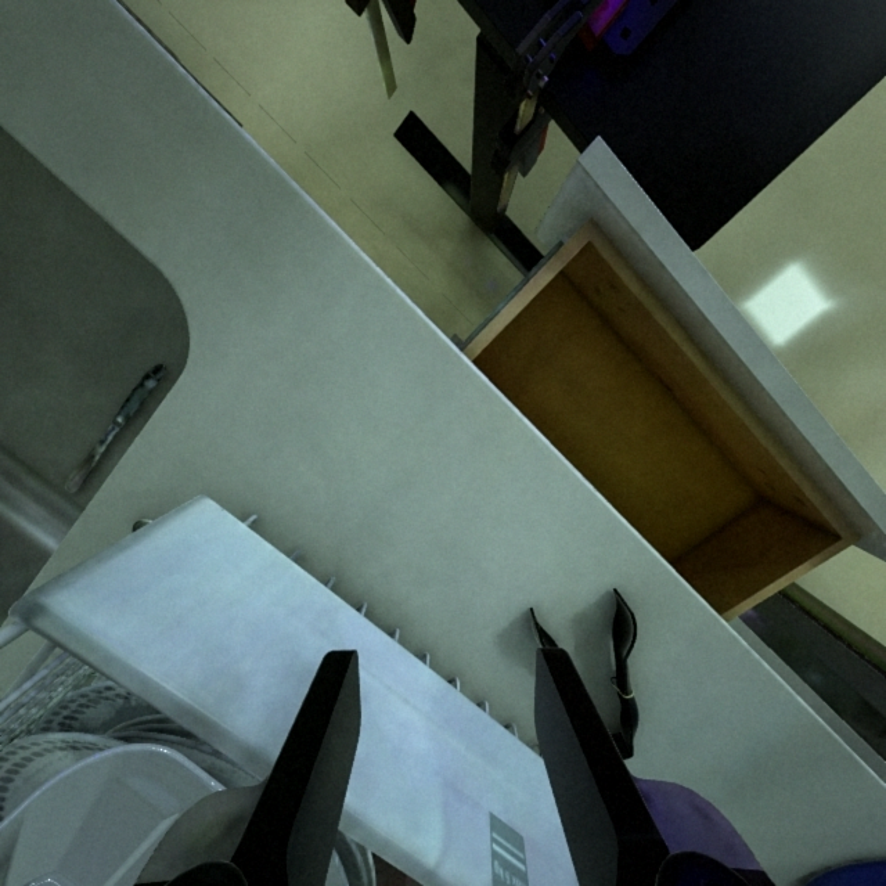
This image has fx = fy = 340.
measured fingertip distance to the spot at (362,793): 6.0 inches
hand-cam up/down offset from the tool axis to the spot at (525,846): 8.2 inches down
the spot at (572,648) lateral side vs the fingertips: right
the spot at (572,648) axial distance ahead of gripper: 7.5 inches
fingertip approach offset of the spot at (525,846): 4.2 inches
L/R of the spot at (525,846) w.r.t. gripper: right
